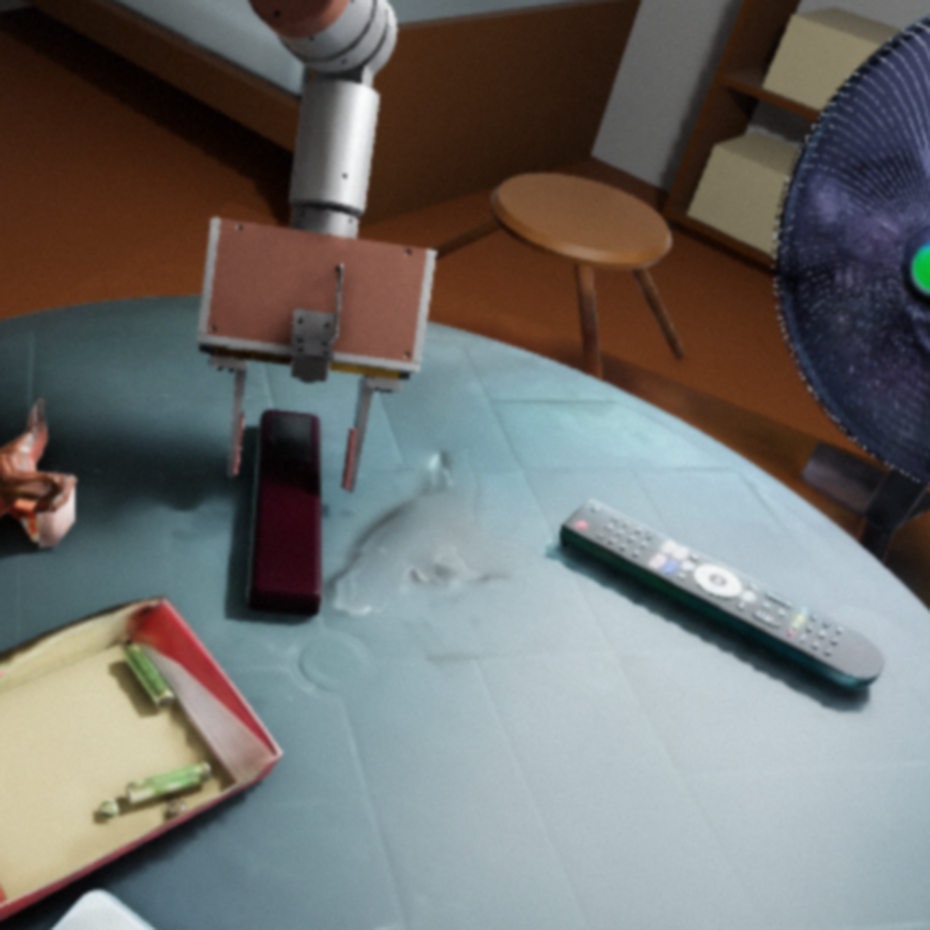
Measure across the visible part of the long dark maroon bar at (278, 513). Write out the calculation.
True size ≈ 4.6 cm
Edge pixels: (252, 513), (320, 513)
Size in pixels = 320 − 252 = 68 px
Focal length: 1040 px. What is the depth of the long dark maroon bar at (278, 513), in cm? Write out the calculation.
Distance = focal length × true size / size in pixels = 1040 × 4.6 / 68 = 70.4 cm
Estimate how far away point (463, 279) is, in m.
2.58
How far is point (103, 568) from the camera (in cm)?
66.1
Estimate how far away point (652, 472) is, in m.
0.84
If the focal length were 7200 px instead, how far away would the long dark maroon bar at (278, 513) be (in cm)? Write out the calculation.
Distance = focal length × true size / size in pixels = 7200 × 4.6 / 68 = 487.1 cm
